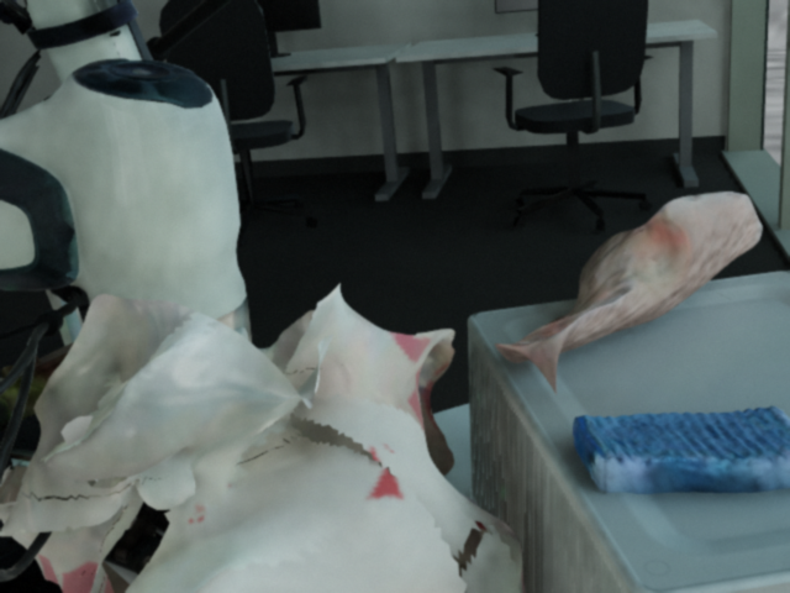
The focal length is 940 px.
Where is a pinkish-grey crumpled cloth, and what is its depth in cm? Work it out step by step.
Pixel: (628, 281)
Edges: (602, 244), (656, 318)
Size in pixels = √((656 - 602)² + (318 - 244)²) = 92 px
Real size ≈ 6.6 cm
Depth = focal length × real size / size in pixels = 940 × 6.6 / 92 = 67.4 cm
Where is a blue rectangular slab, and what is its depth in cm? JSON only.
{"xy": [737, 442], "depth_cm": 47.7}
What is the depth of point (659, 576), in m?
0.403
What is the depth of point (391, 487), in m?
0.466
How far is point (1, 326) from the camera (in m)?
1.241
